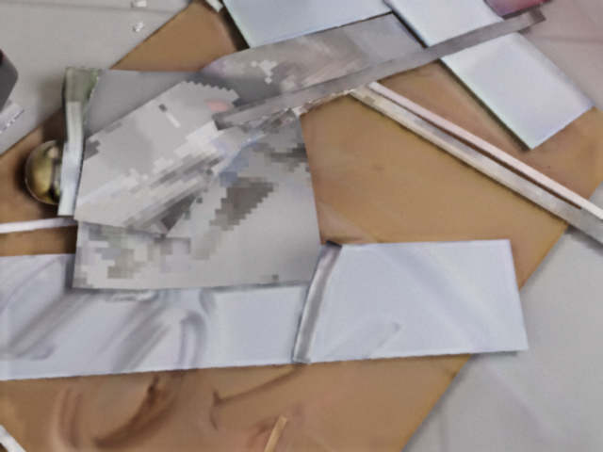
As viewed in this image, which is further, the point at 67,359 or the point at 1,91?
the point at 67,359

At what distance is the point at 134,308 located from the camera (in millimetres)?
397

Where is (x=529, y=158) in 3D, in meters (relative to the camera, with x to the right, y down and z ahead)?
(0.150, -0.044, 0.470)

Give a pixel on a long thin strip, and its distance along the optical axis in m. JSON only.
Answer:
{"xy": [495, 170], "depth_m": 0.459}

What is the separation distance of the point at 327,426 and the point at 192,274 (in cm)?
11.3

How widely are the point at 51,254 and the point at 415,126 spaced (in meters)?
0.240

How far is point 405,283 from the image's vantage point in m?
0.421

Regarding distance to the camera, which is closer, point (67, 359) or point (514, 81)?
point (67, 359)

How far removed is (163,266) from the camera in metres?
0.406

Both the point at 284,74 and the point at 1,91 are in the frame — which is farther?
the point at 284,74

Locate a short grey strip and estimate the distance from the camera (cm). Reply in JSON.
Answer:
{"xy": [323, 280], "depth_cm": 41.3}

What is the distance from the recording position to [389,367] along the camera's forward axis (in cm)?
40.2

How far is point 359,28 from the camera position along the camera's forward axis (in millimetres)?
489

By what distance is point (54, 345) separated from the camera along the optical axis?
0.385m

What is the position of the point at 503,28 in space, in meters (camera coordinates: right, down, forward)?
(0.143, -0.139, 0.503)

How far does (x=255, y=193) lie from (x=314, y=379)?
116 mm

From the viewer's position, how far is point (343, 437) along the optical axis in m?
0.385

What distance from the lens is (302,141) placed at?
0.450 m

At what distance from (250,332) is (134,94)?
16.7cm
